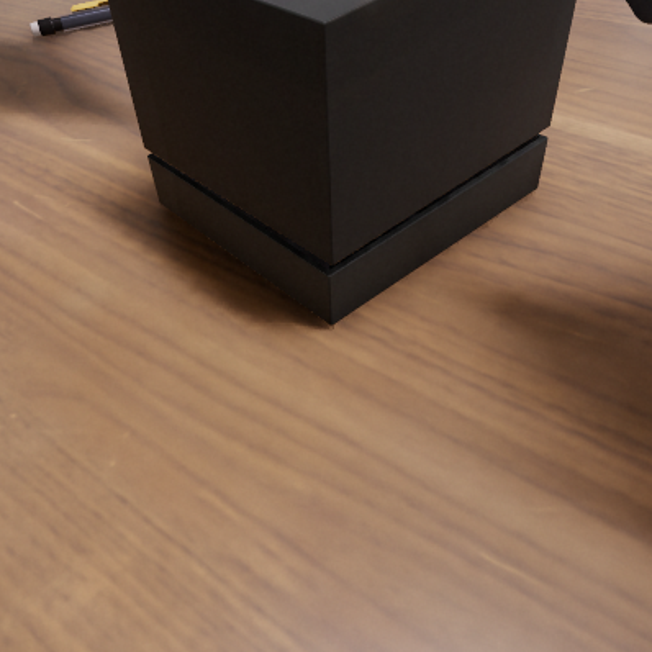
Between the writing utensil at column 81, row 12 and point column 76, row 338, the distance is 230 millimetres.
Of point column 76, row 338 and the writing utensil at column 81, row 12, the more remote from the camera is the writing utensil at column 81, row 12.
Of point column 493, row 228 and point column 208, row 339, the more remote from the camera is point column 493, row 228.
